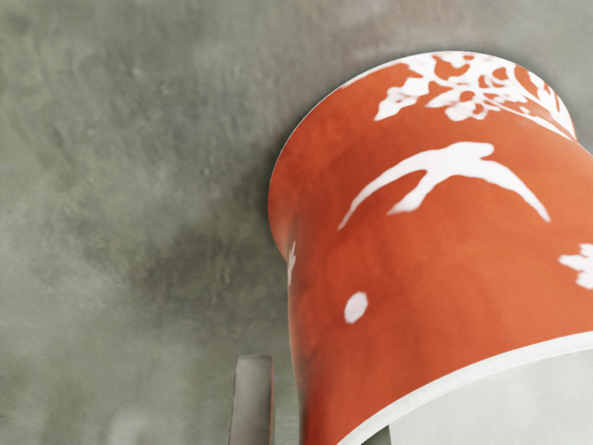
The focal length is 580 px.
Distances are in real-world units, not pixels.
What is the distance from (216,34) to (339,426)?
0.312ft

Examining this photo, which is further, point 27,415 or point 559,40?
point 27,415

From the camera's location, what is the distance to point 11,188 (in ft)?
0.529

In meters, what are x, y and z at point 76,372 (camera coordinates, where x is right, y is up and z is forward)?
(-0.081, -0.055, 0.213)

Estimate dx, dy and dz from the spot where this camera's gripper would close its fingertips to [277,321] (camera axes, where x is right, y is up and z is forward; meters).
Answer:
(-0.009, -0.001, 0.083)

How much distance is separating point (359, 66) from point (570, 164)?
0.059 metres

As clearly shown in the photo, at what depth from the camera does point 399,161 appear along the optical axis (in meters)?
0.120

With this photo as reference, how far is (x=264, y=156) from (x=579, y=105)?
89 mm

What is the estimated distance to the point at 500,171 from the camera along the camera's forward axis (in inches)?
4.26

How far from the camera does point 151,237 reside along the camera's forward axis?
0.579 feet

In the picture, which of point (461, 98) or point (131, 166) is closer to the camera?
point (461, 98)

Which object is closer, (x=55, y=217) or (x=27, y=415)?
(x=55, y=217)

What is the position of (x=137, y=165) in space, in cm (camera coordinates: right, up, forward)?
(-4.4, 1.6, 16.0)

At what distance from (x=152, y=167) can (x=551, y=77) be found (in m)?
0.111

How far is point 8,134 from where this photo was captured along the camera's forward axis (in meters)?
0.151

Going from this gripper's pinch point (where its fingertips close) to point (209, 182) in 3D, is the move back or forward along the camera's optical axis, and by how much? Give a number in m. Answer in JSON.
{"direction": "forward", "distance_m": 0.044}

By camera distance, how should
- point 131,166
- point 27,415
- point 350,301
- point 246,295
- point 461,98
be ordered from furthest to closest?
1. point 27,415
2. point 246,295
3. point 131,166
4. point 461,98
5. point 350,301

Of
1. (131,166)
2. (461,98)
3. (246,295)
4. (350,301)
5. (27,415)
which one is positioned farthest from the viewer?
(27,415)

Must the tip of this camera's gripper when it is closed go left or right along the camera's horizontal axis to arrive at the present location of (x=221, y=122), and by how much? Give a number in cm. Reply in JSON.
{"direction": "left", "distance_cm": 2.2}

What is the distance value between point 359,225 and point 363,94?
4.4 cm

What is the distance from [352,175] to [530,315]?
56 millimetres

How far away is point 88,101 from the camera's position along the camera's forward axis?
14.7 cm

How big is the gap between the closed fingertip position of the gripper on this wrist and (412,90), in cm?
7.2

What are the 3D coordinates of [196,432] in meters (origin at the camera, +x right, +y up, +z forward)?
(-0.042, -0.088, 0.244)

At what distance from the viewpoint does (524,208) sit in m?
0.100

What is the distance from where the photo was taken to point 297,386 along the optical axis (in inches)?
4.68

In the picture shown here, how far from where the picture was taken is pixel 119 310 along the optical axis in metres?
0.195
